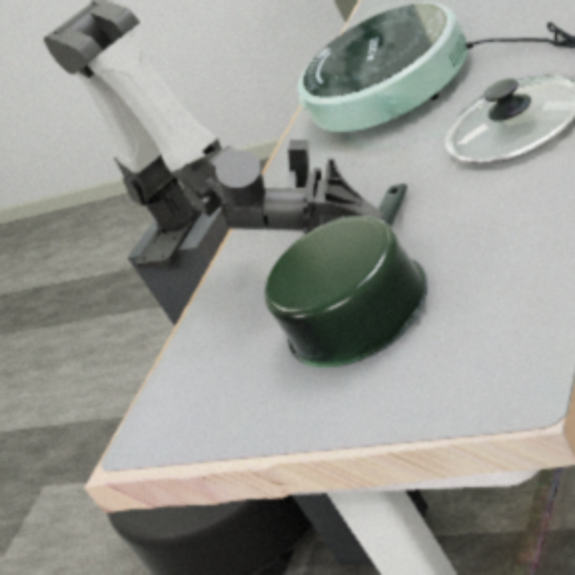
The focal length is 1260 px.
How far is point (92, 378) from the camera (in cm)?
329.8
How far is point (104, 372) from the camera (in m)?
3.293
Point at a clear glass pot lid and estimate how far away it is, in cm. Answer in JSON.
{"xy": [538, 104], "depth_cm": 166.8}
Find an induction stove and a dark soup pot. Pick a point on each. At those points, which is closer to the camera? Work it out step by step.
Induction stove: at (398, 74), depth ≈ 181.9 cm
Dark soup pot: at (358, 314), depth ≈ 143.3 cm
Depths: 143.3 < 181.9
Answer: dark soup pot
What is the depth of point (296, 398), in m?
1.470
